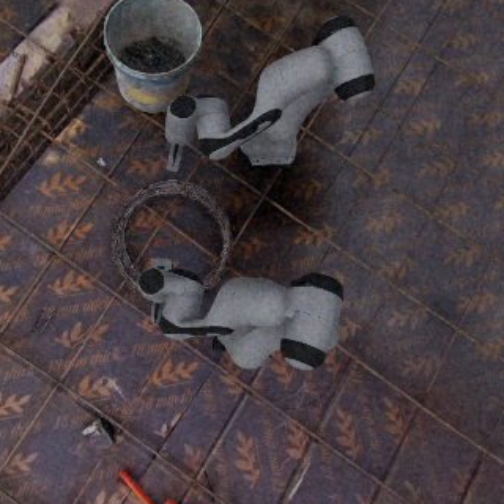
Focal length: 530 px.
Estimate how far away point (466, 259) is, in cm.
200.4
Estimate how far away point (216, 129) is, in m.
1.455
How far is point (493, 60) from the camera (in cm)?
223.0
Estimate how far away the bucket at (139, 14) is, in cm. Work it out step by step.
Physical span ≈ 29.2 cm
Edge pixels: (107, 51), (199, 51)
Span in pixels = 199 − 107 = 92 px
Depth = focal length × physical span / span in pixels = 530 × 29.2 / 92 = 168.2 cm
